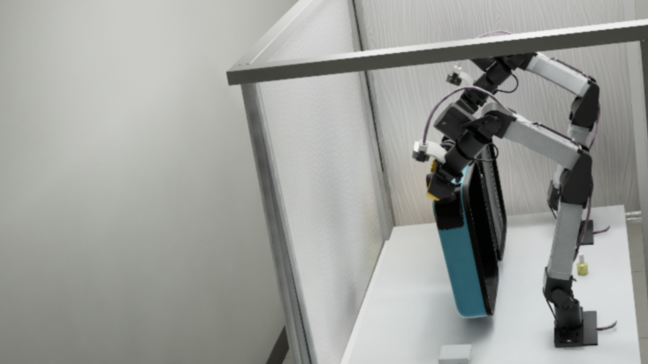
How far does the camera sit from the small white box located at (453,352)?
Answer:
Approx. 292 centimeters.
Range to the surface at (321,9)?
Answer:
Approx. 333 centimeters.
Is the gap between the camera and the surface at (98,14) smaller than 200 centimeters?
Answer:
No.
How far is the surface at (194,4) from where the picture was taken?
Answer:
Approx. 416 centimeters.
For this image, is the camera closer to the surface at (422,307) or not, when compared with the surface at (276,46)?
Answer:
No.
